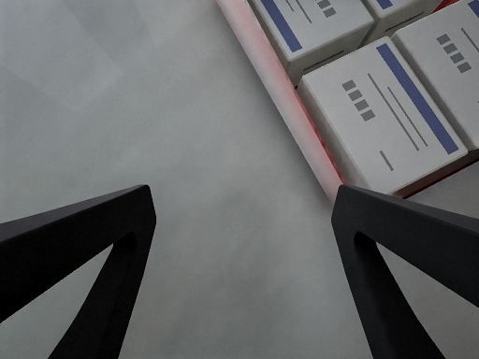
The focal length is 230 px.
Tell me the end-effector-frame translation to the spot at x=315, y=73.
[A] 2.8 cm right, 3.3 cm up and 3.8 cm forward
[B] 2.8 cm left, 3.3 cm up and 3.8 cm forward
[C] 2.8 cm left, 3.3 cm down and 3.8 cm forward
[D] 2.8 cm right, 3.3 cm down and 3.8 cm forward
A
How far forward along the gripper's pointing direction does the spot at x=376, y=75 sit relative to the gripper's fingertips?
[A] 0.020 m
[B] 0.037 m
B
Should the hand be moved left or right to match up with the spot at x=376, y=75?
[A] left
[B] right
B
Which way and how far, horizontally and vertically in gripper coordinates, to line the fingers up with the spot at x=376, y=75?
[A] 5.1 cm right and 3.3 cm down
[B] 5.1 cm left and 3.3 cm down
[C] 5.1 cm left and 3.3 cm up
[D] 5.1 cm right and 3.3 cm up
D
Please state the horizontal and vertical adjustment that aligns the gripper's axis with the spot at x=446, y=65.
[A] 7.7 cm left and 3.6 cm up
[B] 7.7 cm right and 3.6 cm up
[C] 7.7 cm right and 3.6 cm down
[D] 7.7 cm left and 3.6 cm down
B
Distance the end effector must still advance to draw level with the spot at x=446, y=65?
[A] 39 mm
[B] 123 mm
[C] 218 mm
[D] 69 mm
A
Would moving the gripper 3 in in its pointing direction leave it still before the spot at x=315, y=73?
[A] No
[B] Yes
A
